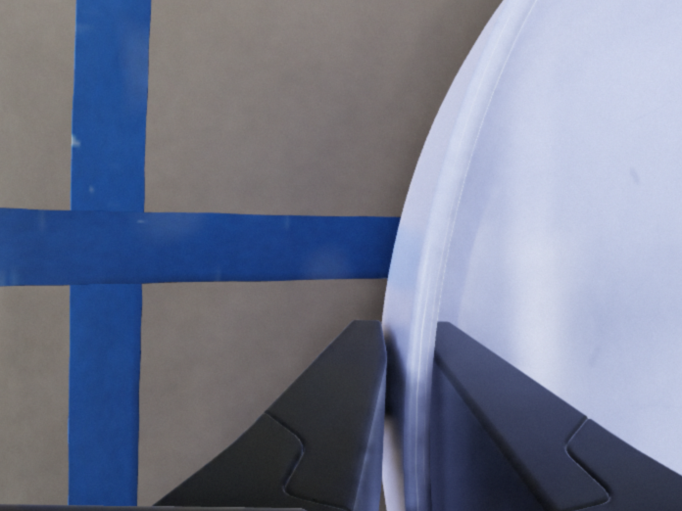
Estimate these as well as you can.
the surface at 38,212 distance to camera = 11.0 cm.
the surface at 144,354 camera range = 11.8 cm.
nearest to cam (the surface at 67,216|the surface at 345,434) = The surface at 345,434.
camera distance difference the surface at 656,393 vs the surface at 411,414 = 6.5 cm.
